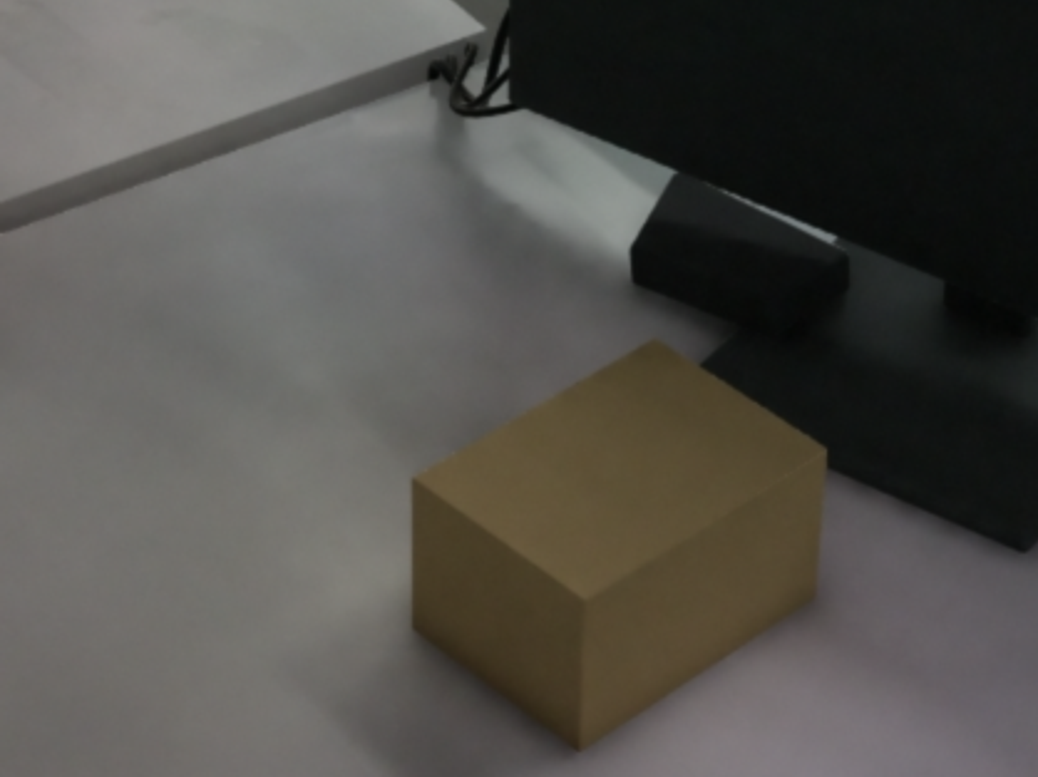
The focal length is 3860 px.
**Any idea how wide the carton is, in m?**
about 0.18 m

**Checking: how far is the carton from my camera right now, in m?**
about 1.62 m

